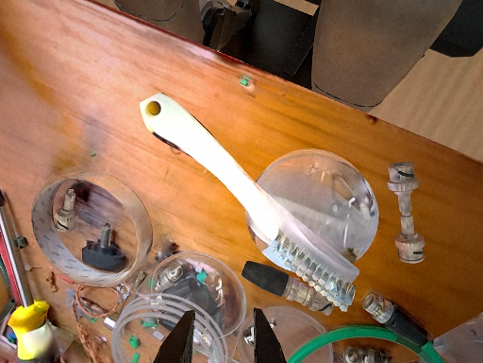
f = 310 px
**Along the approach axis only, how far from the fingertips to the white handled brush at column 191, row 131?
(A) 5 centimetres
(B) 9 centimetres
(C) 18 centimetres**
B

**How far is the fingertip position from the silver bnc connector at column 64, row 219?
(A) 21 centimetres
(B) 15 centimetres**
B

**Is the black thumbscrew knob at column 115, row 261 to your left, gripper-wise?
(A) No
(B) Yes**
B

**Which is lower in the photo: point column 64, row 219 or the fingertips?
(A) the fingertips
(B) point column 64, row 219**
A

